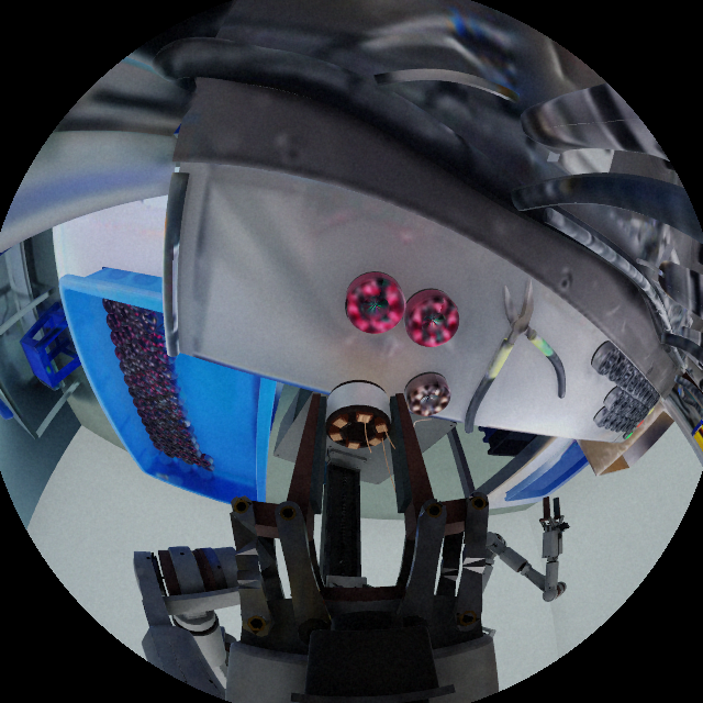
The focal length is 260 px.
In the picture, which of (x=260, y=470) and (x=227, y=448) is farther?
(x=227, y=448)

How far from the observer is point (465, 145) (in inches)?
3.13

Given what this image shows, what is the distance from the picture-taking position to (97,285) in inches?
7.48

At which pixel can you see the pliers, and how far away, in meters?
(519, 326), 0.158 meters

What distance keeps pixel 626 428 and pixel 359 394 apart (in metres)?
0.53

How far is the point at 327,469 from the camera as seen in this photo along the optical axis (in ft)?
3.14

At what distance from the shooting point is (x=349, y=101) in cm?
7.1

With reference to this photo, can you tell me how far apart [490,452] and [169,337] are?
1098 mm

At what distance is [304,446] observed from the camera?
0.353 feet

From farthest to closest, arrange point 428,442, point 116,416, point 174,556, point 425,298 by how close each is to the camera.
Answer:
point 428,442, point 116,416, point 174,556, point 425,298

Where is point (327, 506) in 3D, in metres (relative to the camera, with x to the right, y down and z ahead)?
(-0.086, 0.564, 0.809)

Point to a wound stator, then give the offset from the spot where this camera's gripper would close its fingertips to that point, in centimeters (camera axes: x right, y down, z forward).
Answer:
[346,423], offset (-0.6, 0.4, -1.7)

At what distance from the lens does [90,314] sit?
0.25m

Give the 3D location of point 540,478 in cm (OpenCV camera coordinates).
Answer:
(70.5, 47.2, 68.5)

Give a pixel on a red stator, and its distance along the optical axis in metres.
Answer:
(441, 315), 0.151 metres

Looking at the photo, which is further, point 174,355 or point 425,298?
point 174,355

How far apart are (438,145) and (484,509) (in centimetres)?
14.9

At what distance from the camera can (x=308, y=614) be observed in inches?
1.84

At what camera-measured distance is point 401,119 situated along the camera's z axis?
0.243 feet
